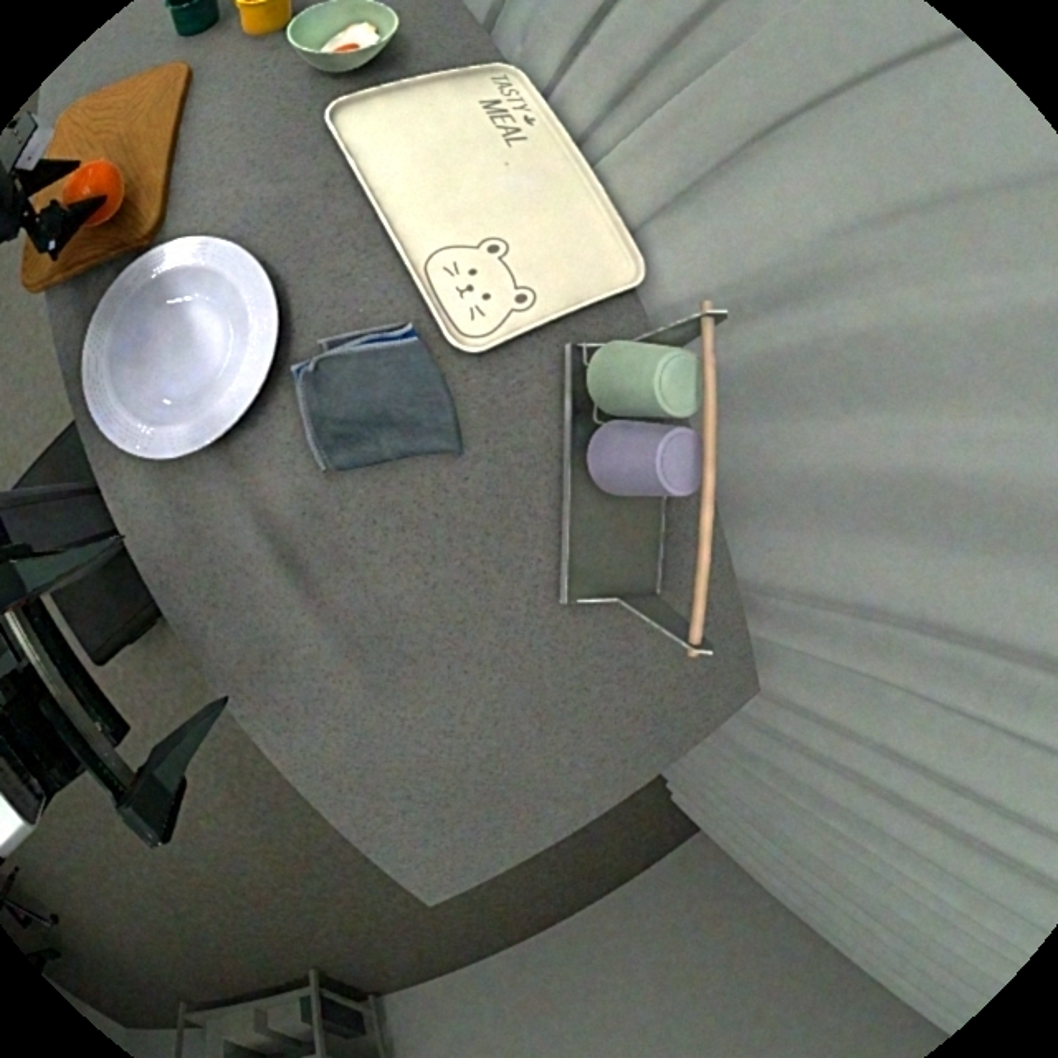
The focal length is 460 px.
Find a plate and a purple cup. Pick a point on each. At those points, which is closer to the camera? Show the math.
Plate: at (207, 352), depth ≈ 35.0 cm
Purple cup: at (657, 473), depth ≈ 38.8 cm
Depths: 35.0 < 38.8
Closer: plate
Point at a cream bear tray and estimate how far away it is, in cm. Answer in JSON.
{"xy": [508, 270], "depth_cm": 44.4}
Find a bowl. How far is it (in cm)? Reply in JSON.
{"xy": [331, 57], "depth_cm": 27.5}
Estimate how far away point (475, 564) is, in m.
0.48
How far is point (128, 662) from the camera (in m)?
0.97
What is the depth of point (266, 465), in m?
0.39
